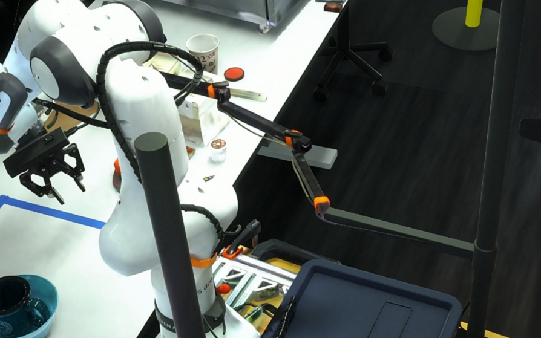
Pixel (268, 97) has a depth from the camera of 2.45 meters.
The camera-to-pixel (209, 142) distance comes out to 2.32 meters.
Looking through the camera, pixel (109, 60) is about 1.35 meters away.
